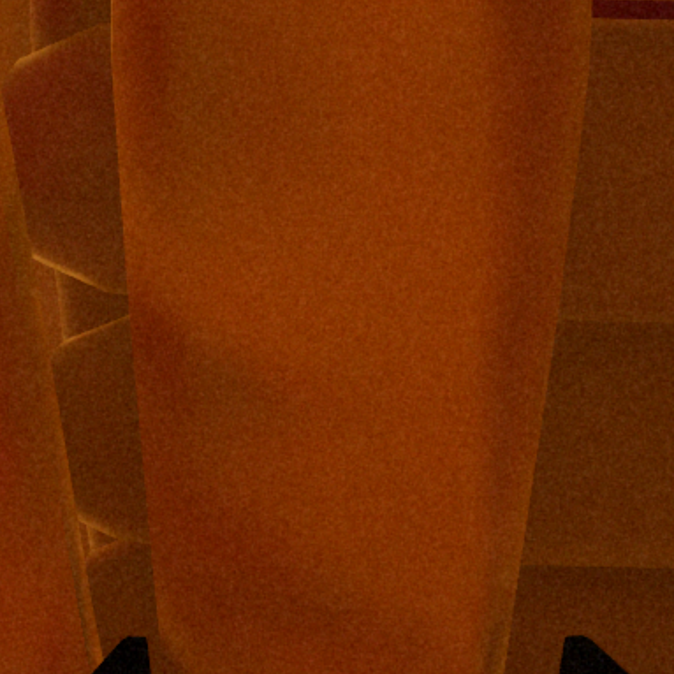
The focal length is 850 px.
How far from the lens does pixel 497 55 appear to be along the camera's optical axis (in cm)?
7.1

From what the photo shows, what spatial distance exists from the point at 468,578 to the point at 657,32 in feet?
0.30

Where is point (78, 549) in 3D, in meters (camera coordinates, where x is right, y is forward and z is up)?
(-0.038, 0.126, -0.032)

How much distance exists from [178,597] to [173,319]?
39 millimetres

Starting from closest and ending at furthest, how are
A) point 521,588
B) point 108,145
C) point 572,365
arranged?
point 108,145
point 572,365
point 521,588

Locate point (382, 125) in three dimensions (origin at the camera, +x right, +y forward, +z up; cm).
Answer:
(0.4, 7.0, 1.7)

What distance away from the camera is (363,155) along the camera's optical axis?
0.07 meters

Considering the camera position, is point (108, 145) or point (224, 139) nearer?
point (224, 139)

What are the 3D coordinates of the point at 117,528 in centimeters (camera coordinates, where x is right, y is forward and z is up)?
(-4.1, 16.0, -3.6)

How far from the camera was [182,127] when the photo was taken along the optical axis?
74 millimetres

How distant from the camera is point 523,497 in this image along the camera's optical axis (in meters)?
0.10

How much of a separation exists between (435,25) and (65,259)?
8.9cm

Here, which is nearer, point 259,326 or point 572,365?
point 259,326

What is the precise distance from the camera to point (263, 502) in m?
0.09

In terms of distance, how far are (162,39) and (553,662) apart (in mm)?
149

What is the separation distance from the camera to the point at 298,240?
0.07m

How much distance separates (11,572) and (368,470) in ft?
0.16

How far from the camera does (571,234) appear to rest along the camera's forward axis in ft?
0.42

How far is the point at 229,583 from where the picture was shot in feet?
0.32

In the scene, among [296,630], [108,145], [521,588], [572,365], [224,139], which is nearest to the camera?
[224,139]

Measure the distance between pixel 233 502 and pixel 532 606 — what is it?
0.358ft

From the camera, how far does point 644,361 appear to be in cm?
15.6

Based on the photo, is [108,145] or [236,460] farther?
[108,145]
